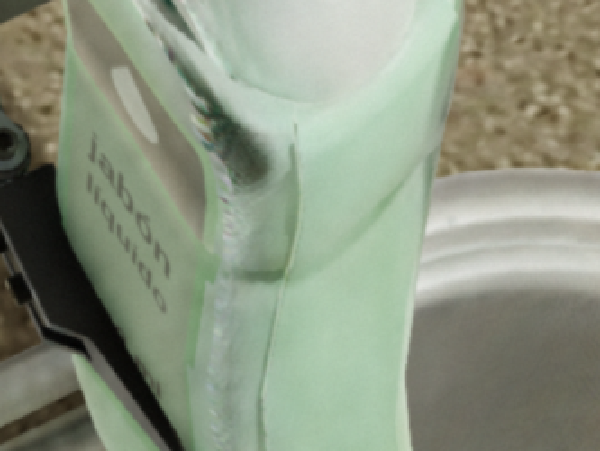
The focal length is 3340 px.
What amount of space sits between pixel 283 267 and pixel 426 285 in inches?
9.27

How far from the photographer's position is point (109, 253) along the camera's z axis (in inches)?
22.21

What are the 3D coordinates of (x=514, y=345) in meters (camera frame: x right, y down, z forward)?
(0.049, 0.028, 0.768)

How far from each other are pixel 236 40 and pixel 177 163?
0.182 feet

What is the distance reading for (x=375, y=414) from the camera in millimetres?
576

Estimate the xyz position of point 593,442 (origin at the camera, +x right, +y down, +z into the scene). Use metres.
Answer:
(0.071, 0.053, 0.811)

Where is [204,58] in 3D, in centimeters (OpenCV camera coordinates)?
(-1.3, -2.2, 44.7)

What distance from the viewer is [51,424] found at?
72.7 cm

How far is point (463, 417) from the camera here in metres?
0.799

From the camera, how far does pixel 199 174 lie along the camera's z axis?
482 millimetres

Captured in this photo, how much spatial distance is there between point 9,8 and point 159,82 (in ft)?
0.482

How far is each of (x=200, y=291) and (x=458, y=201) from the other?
230mm

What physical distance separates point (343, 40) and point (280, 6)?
12 mm

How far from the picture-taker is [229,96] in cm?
44.7

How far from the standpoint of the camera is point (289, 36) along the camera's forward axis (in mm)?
441

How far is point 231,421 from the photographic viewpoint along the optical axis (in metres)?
0.558

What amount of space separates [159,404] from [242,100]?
147mm

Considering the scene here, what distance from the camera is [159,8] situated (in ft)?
1.468
